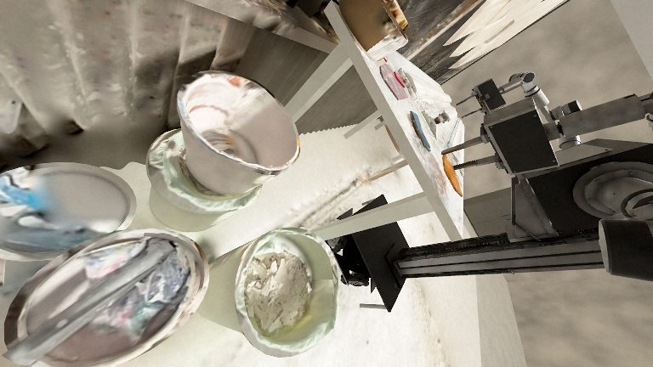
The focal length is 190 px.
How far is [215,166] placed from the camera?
408 millimetres

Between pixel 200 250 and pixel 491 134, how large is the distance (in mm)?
753

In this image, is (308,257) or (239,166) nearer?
(239,166)

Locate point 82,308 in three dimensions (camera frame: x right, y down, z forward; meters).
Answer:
(-0.460, 0.237, 0.361)

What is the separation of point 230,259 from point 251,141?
382 millimetres

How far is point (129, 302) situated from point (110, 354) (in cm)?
8.6

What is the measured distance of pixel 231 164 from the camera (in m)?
0.392

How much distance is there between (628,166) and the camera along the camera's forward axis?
47.2cm

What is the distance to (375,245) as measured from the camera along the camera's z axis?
1.051 metres

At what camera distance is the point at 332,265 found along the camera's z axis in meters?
0.582

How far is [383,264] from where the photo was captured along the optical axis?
40.96 inches

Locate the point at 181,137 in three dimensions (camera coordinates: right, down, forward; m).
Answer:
(-0.419, -0.134, 0.551)

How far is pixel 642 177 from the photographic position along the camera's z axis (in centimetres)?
45.8

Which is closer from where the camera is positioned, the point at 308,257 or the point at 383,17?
the point at 383,17

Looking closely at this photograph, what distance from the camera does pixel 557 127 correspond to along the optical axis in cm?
36.9

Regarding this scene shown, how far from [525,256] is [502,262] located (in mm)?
92

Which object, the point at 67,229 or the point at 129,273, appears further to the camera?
the point at 67,229
